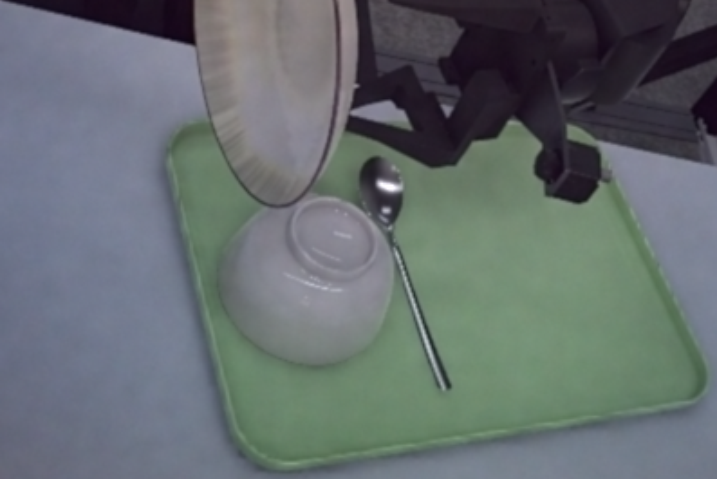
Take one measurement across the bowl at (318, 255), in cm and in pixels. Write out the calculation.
True size: about 11.2 cm
Edge pixels: (249, 219), (371, 341)
Size in pixels = sqrt((371 - 249)^2 + (341 - 219)^2) = 173 px
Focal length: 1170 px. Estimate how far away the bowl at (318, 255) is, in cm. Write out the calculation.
Depth = focal length * true size / size in pixels = 1170 * 11.2 / 173 = 75.7 cm
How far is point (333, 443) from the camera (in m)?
0.72
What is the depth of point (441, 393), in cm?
78.0
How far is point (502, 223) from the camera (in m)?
0.90
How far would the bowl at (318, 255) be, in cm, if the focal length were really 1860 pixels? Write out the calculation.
Depth = focal length * true size / size in pixels = 1860 * 11.2 / 173 = 120.4 cm
